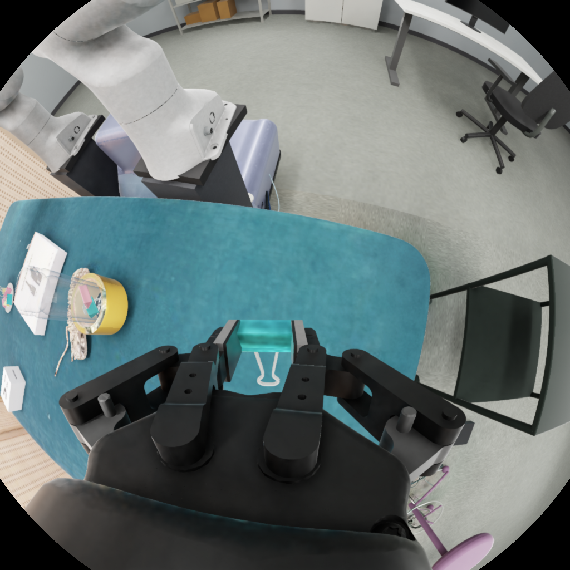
Question: The yellow tape roll at x=110, y=295 and the stool at x=413, y=506: which of them is farther from the lens?
Answer: stool

Question: So how far is the black furniture at x=500, y=329 from the yellow tape roll at x=110, y=295 (m)?
Answer: 1.122

Question: Identify whichever of the black furniture at x=500, y=329 and the teal binder clip at x=281, y=334 lies farther from the camera.
Answer: black furniture

Question: Next: pixel x=381, y=272 or the clear container at x=57, y=303, which is closer to the camera?
Answer: clear container at x=57, y=303

Question: Say which is nearer to the lens: pixel x=138, y=225 or pixel x=466, y=406.
Answer: pixel x=138, y=225

Question: How far does the camera sit from pixel x=411, y=376 (m)?
Answer: 0.302

Question: For this image, determine the depth of pixel x=71, y=220. Use m.
Answer: 0.387

